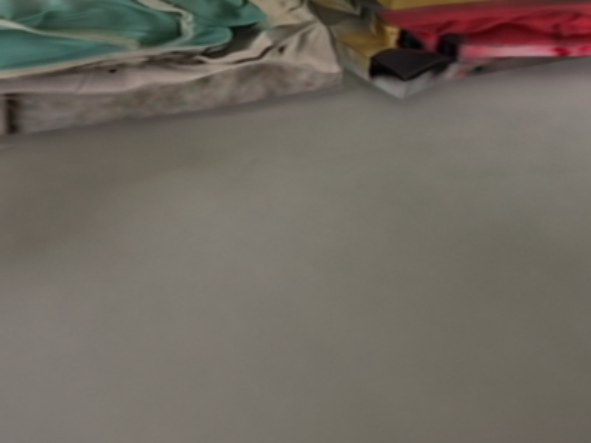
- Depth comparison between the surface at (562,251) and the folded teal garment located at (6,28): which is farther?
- The folded teal garment located at (6,28).
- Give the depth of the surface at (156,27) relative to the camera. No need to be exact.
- Roughly 0.30 m.
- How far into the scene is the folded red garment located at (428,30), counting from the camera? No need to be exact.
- Roughly 0.31 m.
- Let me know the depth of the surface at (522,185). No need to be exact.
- Roughly 0.25 m.
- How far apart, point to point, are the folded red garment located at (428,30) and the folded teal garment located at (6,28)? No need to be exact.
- Roughly 0.22 m.
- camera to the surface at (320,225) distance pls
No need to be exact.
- Roughly 0.23 m.
